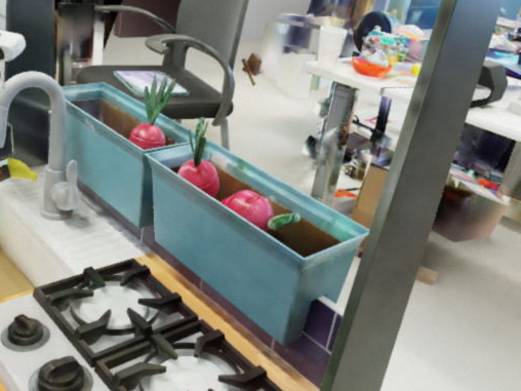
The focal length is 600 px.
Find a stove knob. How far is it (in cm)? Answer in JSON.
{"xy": [26, 336], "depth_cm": 61.4}
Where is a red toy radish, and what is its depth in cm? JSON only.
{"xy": [205, 173], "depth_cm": 69.1}
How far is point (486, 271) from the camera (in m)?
2.043
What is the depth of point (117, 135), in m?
0.762
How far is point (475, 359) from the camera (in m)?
1.609
